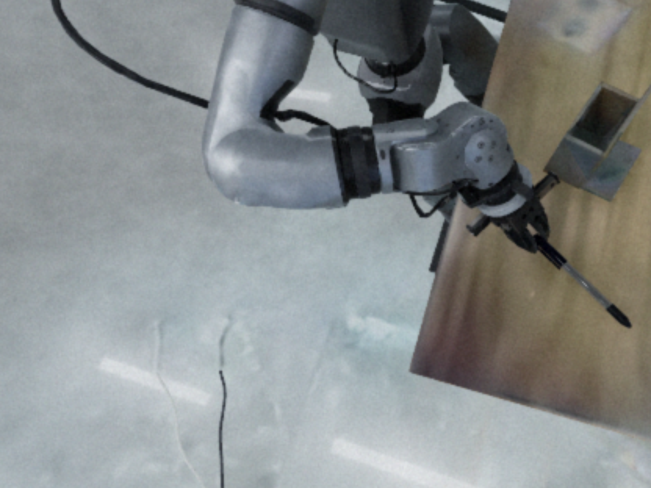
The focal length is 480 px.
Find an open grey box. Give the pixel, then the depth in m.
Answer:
(595, 127), 0.544 m

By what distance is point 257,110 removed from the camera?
15.36 inches

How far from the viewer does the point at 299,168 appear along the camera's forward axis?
38.6cm

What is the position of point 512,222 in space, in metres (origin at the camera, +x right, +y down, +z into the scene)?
(0.183, -0.021, 0.448)

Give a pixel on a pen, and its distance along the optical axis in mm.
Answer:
(590,288), 477 mm

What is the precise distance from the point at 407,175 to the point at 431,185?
22 millimetres

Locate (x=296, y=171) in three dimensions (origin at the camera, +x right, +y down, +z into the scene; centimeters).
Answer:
(-2.2, -5.8, 38.7)

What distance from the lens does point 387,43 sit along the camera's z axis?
547mm

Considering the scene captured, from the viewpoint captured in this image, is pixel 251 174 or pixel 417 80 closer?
pixel 251 174

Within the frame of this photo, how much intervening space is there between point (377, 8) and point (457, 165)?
0.210 m

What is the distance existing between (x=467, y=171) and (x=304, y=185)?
5.57 inches

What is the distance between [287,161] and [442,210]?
0.492m

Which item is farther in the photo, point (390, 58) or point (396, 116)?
point (396, 116)

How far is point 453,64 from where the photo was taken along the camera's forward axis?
2.600 ft

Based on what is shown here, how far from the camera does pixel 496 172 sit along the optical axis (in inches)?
16.08

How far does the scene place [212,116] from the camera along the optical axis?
39.8 cm

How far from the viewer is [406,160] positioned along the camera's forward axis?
38.5 centimetres

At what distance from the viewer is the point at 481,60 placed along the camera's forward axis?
2.561 ft

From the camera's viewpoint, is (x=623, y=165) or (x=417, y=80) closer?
(x=623, y=165)
